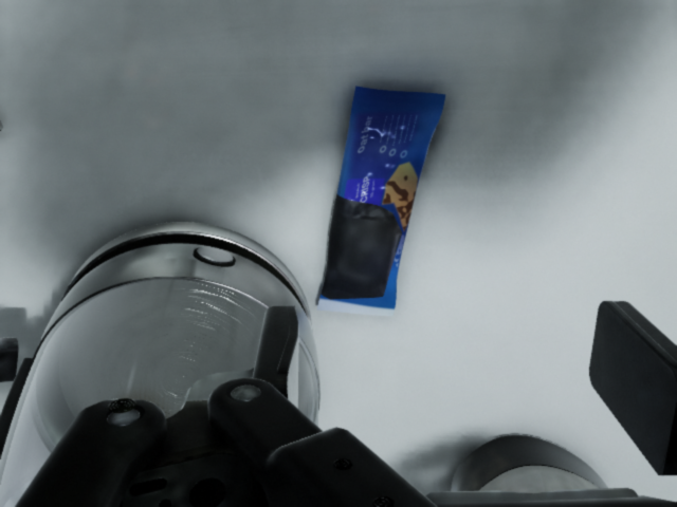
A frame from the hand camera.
> How far does the camera sit from the blue packet seen at column 377, row 194? Reply in plain English.
Seen from the camera, the blue packet seen at column 377, row 194 lies at a depth of 15.6 inches.
> I want to know how far the point at column 285, row 381 is from the camera. Reply in plain English.
From the look of it, the point at column 285, row 381 is 4.9 inches from the camera.
> does the camera sit more than 20 inches from the point at column 633, row 146
Nope
